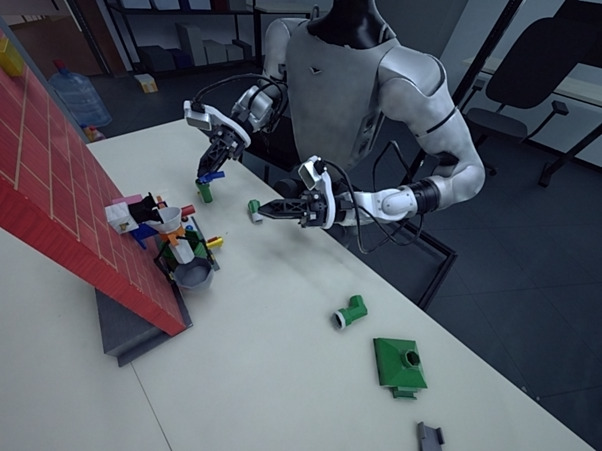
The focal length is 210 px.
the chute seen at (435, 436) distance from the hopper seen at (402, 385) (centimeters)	7
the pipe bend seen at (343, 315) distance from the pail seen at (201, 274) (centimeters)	24
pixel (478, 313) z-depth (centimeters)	122
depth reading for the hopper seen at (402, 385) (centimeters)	30
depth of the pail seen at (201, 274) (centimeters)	34
